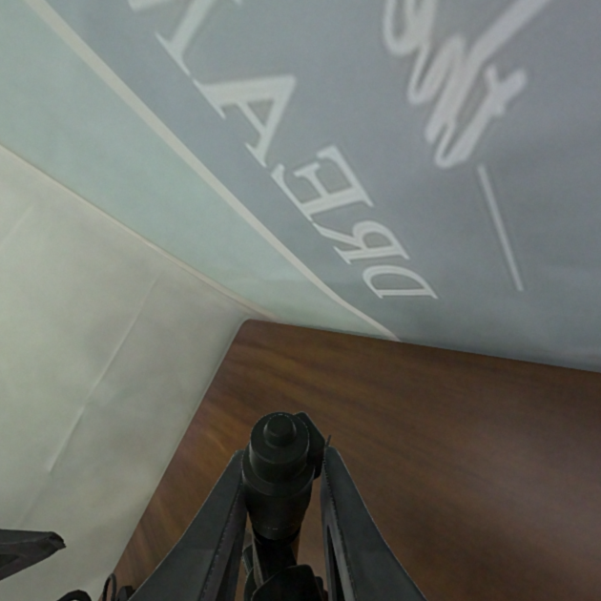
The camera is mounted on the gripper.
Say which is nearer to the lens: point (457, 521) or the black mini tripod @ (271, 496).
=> That's the black mini tripod @ (271, 496).
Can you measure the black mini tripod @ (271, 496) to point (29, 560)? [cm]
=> Around 20.3 cm.
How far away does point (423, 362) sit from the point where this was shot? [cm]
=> Roughly 29.5 cm.
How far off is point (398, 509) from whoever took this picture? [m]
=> Approximately 0.244 m.
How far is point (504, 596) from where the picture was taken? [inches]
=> Roughly 7.2 in.
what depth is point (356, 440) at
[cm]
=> The camera is 29.9 cm from point (356, 440).
